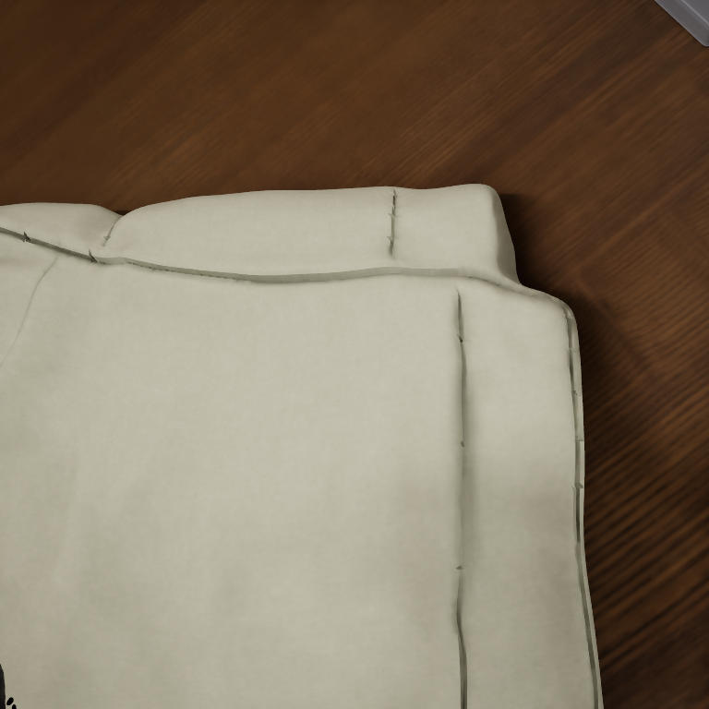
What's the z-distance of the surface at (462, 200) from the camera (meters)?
0.208 meters.

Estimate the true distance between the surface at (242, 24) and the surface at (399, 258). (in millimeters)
139 millimeters.

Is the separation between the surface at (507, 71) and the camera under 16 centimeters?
Nope.

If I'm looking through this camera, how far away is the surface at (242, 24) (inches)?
10.8 inches.

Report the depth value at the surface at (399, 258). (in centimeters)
20.4 centimeters.

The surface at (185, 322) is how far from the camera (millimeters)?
217 millimeters.

